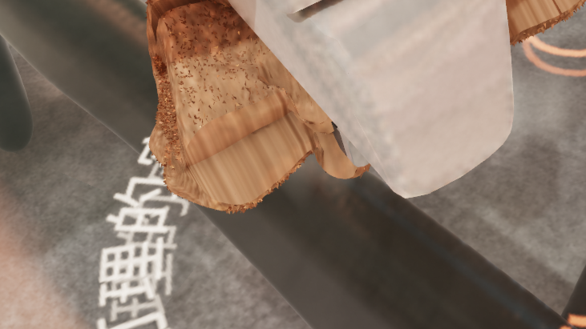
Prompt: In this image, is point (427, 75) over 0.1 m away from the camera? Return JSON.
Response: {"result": true}

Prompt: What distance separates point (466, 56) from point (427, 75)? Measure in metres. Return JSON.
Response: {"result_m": 0.012}

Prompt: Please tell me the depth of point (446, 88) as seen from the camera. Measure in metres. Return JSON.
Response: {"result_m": 0.276}

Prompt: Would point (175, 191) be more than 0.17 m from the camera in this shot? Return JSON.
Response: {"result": true}

